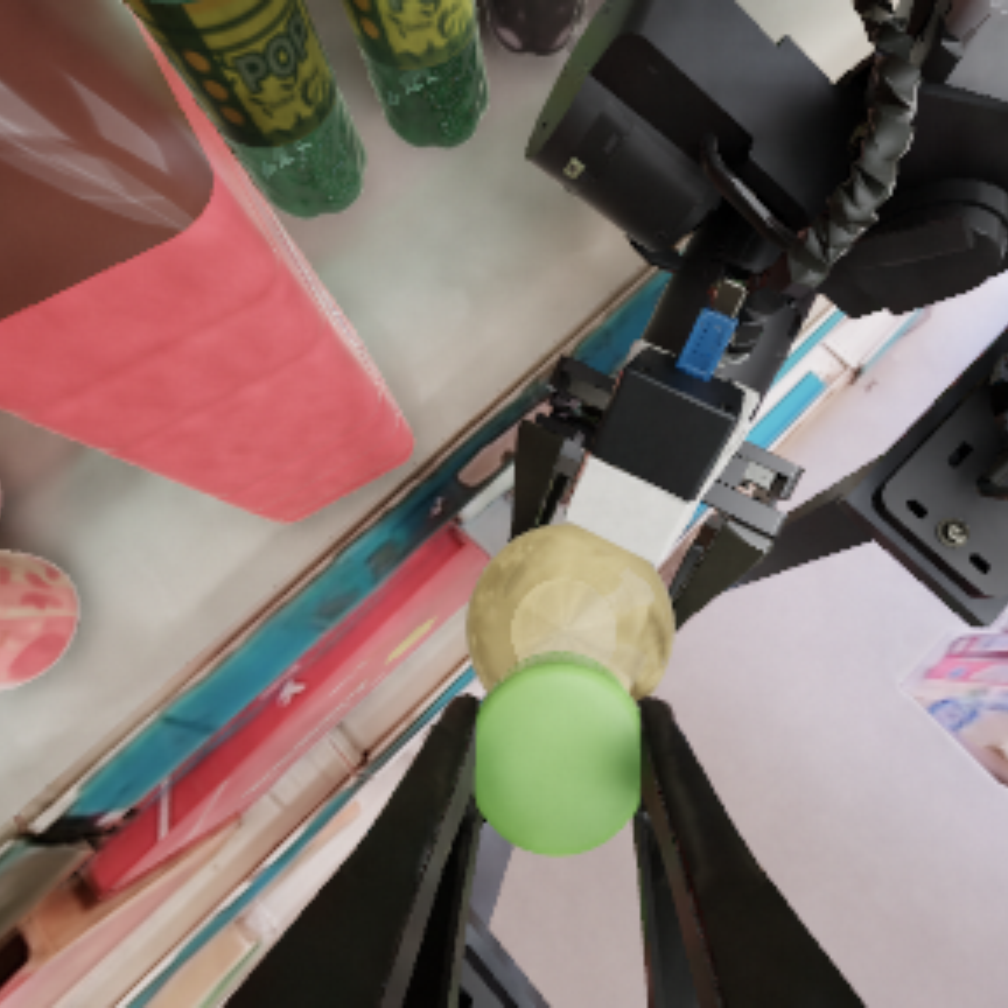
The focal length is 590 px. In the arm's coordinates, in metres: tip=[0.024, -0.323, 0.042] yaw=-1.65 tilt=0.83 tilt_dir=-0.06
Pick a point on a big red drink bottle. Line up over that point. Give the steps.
Big red drink bottle: at (215, 355)
Going straight down, the gripper lands at: (564, 693)
Offset right in the image ≈ -0.102 m
Offset up in the image ≈ 0.092 m
Image right, in the arm's axes = (cos(yaw), sin(yaw)) = (cos(-1.65), sin(-1.65)) = (-0.079, -0.997)
Image up, in the arm's axes = (-sin(yaw), cos(yaw)) = (0.997, -0.079)
Move = offset right × image right + offset up × image up = -0.102 × (-0.079, -0.997) + 0.092 × (0.997, -0.079) = (0.100, 0.094) m
New position = tip + move = (0.024, -0.323) + (0.100, 0.094) = (0.124, -0.229) m
Distance to move = √(0.100² + 0.094²) = 0.137 m
Lined up already (within 0.02 m)? 0.137 ≥ 0.02, so no
